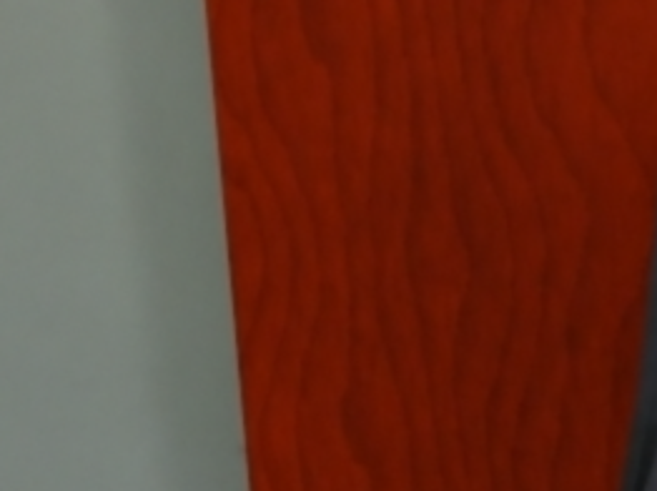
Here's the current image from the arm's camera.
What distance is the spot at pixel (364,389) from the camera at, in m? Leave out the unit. 0.203
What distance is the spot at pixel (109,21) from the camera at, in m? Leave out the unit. 0.297
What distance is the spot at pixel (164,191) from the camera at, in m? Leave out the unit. 0.302
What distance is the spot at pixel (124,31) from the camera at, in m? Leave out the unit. 0.296
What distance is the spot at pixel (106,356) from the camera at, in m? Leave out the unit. 0.321
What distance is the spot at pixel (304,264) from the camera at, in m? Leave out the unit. 0.202
